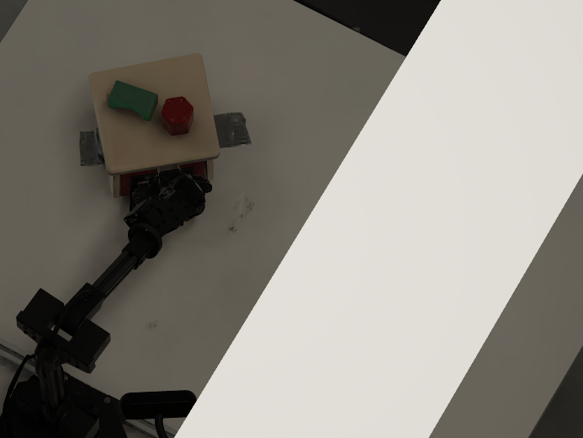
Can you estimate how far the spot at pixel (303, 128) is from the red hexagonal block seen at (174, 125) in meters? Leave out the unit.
0.23
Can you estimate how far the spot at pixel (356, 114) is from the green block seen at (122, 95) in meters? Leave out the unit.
0.34
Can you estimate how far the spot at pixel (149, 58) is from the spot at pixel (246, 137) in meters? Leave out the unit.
0.18
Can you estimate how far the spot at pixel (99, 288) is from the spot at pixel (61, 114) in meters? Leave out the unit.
0.52
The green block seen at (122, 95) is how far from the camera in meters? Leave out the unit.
4.49
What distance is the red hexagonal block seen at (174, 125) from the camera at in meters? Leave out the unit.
4.47
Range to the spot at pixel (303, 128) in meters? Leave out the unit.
4.63
